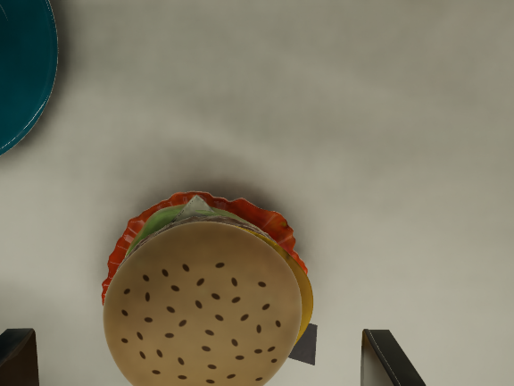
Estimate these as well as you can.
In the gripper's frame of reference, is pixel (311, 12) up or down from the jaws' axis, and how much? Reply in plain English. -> It's 10.3cm up.
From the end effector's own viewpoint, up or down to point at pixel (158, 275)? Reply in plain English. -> Up.
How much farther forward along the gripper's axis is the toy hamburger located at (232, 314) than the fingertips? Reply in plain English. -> Looks like 1.2cm.
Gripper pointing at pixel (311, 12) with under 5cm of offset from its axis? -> No.
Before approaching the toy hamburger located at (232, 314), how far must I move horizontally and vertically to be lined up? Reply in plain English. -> Translate 0.8cm right and 0.3cm up.
